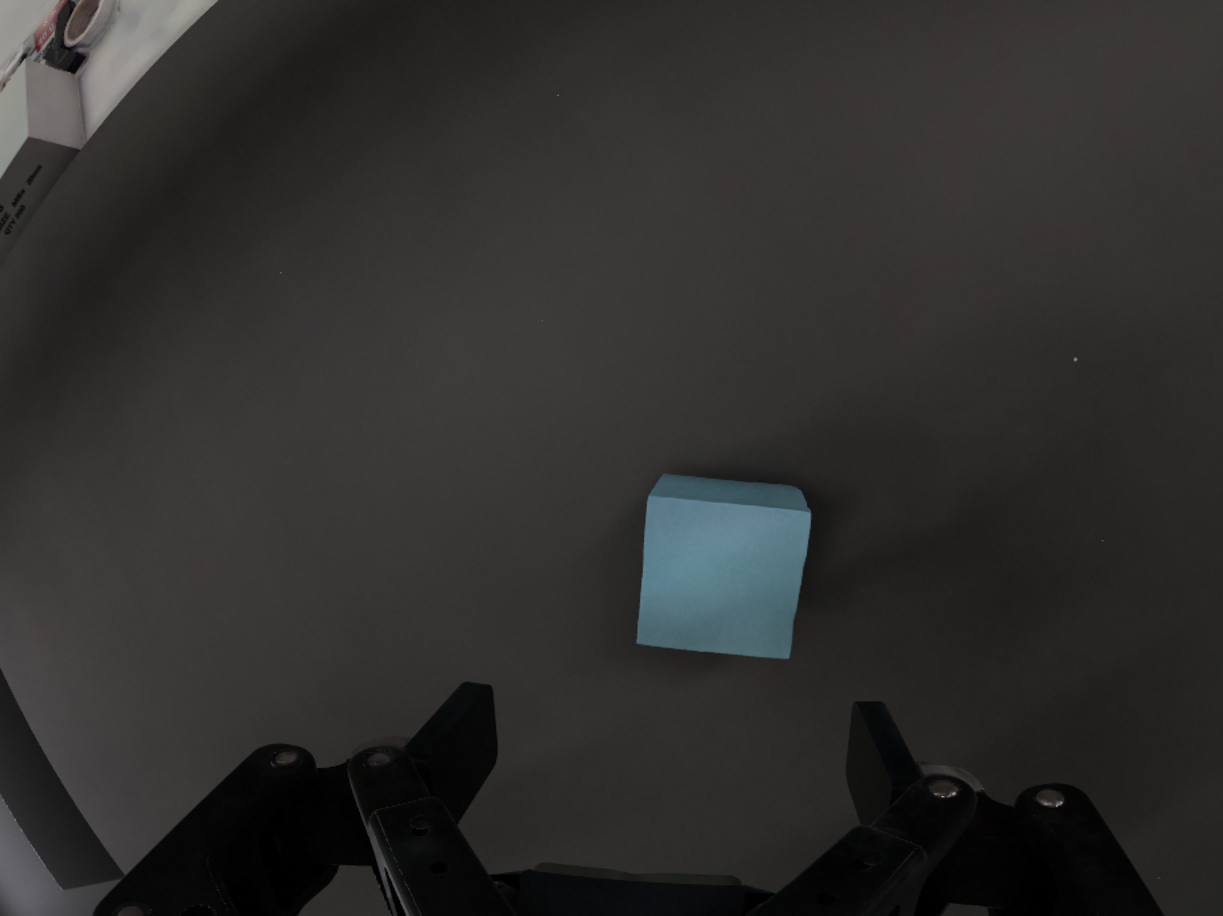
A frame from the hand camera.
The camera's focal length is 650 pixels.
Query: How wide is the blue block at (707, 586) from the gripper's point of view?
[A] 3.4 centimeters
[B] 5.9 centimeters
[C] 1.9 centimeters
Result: B
